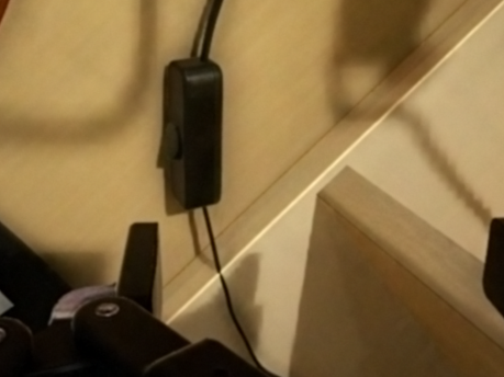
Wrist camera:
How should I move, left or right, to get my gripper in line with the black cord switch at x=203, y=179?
left

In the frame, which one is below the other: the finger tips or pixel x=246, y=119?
the finger tips

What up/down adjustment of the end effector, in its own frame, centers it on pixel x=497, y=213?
down by 6.5 cm

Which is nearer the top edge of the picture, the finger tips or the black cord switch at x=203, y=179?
the black cord switch at x=203, y=179

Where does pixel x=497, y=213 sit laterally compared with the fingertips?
right by 13.2 cm

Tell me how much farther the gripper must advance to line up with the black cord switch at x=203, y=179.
approx. 7.7 cm

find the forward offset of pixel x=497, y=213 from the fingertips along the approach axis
approx. 15.8 cm

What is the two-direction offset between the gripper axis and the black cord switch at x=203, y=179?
left by 2.8 cm, down by 1.2 cm

